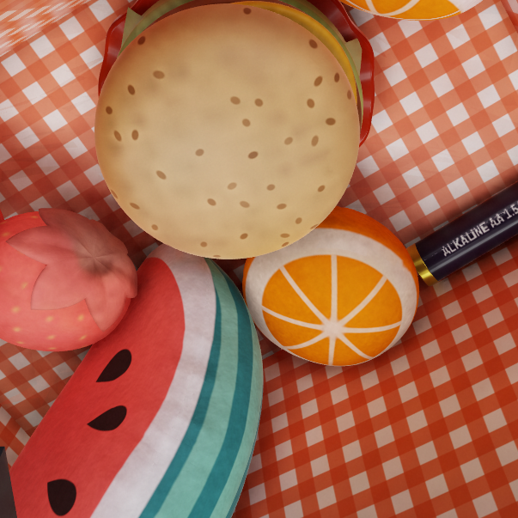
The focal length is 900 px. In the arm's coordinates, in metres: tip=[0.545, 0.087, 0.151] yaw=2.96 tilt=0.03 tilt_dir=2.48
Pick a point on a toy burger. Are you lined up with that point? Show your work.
Toy burger: pixel (218, 78)
Spot straight below the gripper: (319, 149)
Offset right in the image ≈ -0.023 m
Offset up in the image ≈ 0.018 m
Image right, in the arm's axes = (cos(yaw), sin(yaw)) = (cos(2.96), sin(2.96)) = (-0.984, 0.181)
Image up, in the arm's axes = (-sin(yaw), cos(yaw)) = (-0.181, -0.984)
Move = offset right × image right + offset up × image up = -0.023 × (-0.984, 0.181) + 0.018 × (-0.181, -0.984) = (0.019, -0.022) m
Target = tip + move = (0.545, 0.087) + (0.019, -0.022) = (0.564, 0.065) m
Length of the move = √(0.019² + (-0.022)²) = 0.029 m
Lined up (within 0.02 m)? 0.029 ≥ 0.02, so no
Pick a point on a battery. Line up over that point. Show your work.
Battery: pixel (477, 239)
Spot straight below the gripper: (319, 149)
Offset right in the image ≈ 0.053 m
Offset up in the image ≈ -0.049 m
Image right, in the arm's axes = (cos(yaw), sin(yaw)) = (cos(2.96), sin(2.96)) = (-0.984, 0.181)
Image up, in the arm's axes = (-sin(yaw), cos(yaw)) = (-0.181, -0.984)
Move = offset right × image right + offset up × image up = 0.053 × (-0.984, 0.181) + (-0.049) × (-0.181, -0.984) = (-0.043, 0.058) m
Target = tip + move = (0.545, 0.087) + (-0.043, 0.058) = (0.502, 0.145) m
Length of the move = √((-0.043)² + 0.058²) = 0.072 m
Lined up already (within 0.02 m)? 0.072 ≥ 0.02, so no
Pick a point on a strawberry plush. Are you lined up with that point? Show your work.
Strawberry plush: pixel (61, 279)
Spot straight below the gripper: (319, 149)
Offset right in the image ≈ -0.069 m
Offset up in the image ≈ -0.044 m
Image right, in the arm's axes = (cos(yaw), sin(yaw)) = (cos(2.96), sin(2.96)) = (-0.984, 0.181)
Image up, in the arm's axes = (-sin(yaw), cos(yaw)) = (-0.181, -0.984)
Move = offset right × image right + offset up × image up = -0.069 × (-0.984, 0.181) + (-0.044) × (-0.181, -0.984) = (0.076, 0.031) m
Target = tip + move = (0.545, 0.087) + (0.076, 0.031) = (0.621, 0.118) m
Length of the move = √(0.076² + 0.031²) = 0.082 m
Lined up (within 0.02 m)? 0.082 ≥ 0.02, so no
